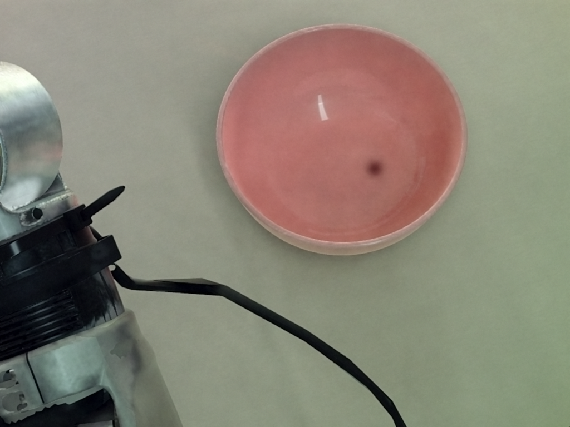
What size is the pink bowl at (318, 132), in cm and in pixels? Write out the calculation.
Real size ≈ 13.3 cm
Edges: (257, 52), (426, 221)
Size in pixels = √((426 − 257)² + (221 − 52)²) = 239 px
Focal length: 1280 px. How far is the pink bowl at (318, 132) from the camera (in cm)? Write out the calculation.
Depth = focal length × real size / size in pixels = 1280 × 13.3 / 239 = 71.2 cm
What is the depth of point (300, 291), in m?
0.70
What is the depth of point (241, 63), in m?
0.76
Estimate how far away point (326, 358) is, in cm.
68.5
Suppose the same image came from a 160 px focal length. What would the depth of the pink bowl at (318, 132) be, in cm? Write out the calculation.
Depth = focal length × real size / size in pixels = 160 × 13.3 / 239 = 8.9 cm
